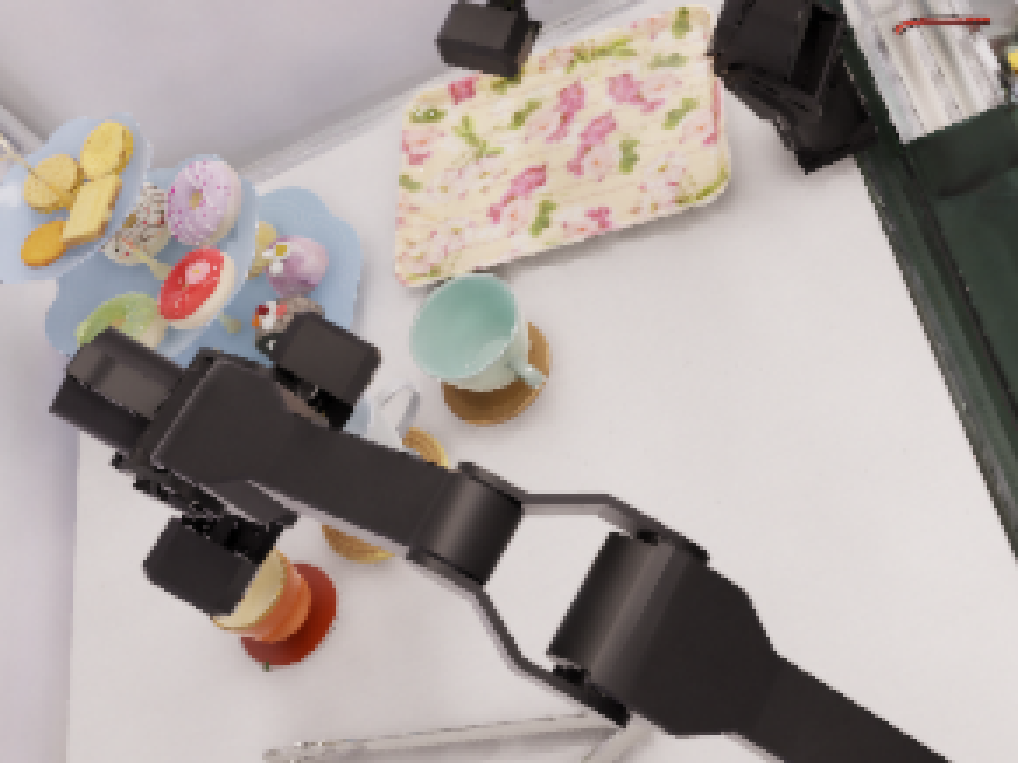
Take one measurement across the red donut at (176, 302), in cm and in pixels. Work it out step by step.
Actual size ≈ 6.6 cm
Edge pixels: (173, 324), (221, 252)
Size in pixels = √((221 − 173)² + (324 − 252)²) = 87 px
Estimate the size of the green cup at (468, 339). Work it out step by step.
Actual size ≈ 9.2 cm
Edge pixels: (448, 280), (487, 391)
Size in pixels = √((487 − 448)² + (391 − 280)²) = 118 px
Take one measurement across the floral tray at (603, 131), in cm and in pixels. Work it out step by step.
Actual size ≈ 29.6 cm
Edge pixels: (399, 190), (723, 96)
Size in pixels = √((723 − 399)² + (190 − 96)²) = 337 px
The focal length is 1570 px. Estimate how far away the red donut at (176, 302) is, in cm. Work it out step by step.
Distance = focal length × actual size ÷ size in pixels = 1570 × 6.6 ÷ 87 = 119.1 cm
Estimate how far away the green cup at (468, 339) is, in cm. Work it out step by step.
Distance = focal length × actual size ÷ size in pixels = 1570 × 9.2 ÷ 118 = 122.4 cm
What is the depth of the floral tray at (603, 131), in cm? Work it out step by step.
Distance = focal length × actual size ÷ size in pixels = 1570 × 29.6 ÷ 337 = 137.9 cm
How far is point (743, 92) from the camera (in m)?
1.12
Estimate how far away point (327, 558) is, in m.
1.18
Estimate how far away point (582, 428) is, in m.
1.16
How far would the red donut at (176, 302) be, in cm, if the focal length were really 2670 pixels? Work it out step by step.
Distance = focal length × actual size ÷ size in pixels = 2670 × 6.6 ÷ 87 = 202.6 cm
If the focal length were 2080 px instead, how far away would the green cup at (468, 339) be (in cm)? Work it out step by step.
Distance = focal length × actual size ÷ size in pixels = 2080 × 9.2 ÷ 118 = 162.2 cm
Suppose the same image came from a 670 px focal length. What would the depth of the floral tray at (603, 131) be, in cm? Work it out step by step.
Distance = focal length × actual size ÷ size in pixels = 670 × 29.6 ÷ 337 = 58.8 cm
